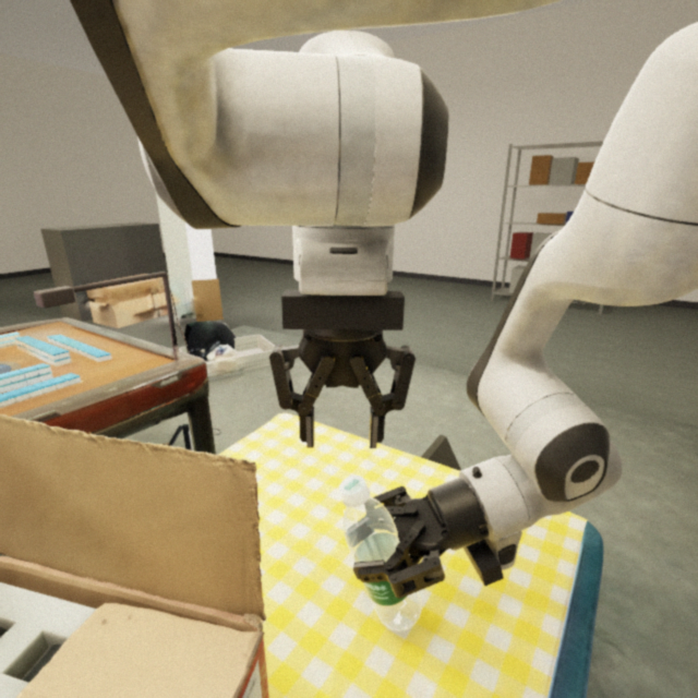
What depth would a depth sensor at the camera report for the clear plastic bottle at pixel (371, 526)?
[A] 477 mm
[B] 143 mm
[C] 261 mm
[A]
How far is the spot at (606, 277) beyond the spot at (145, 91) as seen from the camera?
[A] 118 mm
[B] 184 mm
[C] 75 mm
[B]
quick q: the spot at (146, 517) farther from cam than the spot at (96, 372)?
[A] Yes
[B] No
[B]
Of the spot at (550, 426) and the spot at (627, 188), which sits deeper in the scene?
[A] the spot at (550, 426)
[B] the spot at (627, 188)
[A]
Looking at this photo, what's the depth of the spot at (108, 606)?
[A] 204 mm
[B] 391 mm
[B]
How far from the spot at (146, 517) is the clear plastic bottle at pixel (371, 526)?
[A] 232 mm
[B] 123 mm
[A]
